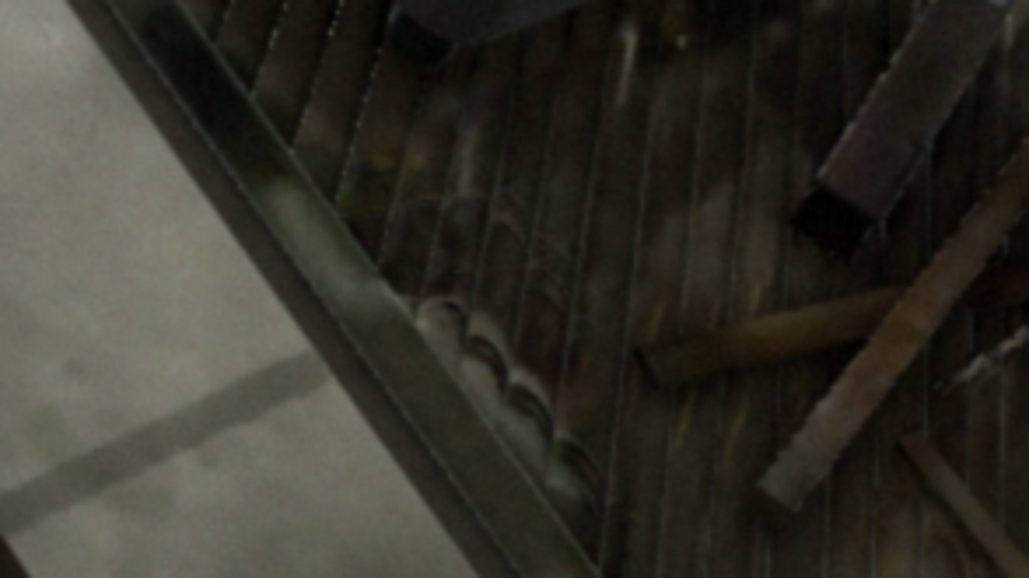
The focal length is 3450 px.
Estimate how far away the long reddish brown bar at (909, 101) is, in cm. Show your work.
Actual size ≈ 2.8 cm
Endpoints: (878, 81), (941, 122)
Size in pixels = √((941 - 878)² + (122 - 81)²) = 75 px
Distance from the camera = focal length × actual size / size in pixels = 3450 × 2.8 / 75 = 128.8 cm
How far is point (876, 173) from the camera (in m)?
1.276
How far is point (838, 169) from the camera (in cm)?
126.8
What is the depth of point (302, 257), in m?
1.167
